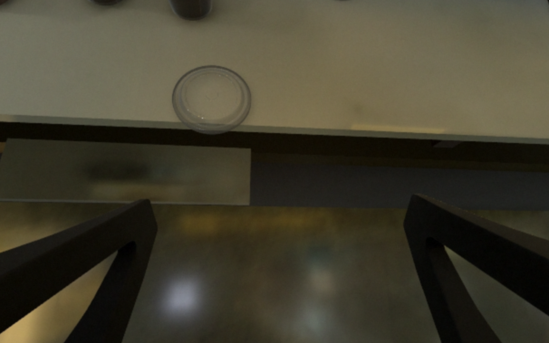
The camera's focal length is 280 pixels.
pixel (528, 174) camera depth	73 cm
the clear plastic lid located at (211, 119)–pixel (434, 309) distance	29 cm
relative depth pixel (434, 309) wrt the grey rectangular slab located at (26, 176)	-33 cm
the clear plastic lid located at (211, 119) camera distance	32 cm
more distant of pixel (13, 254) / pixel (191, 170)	pixel (191, 170)
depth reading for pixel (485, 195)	96 cm
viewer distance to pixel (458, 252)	7 cm
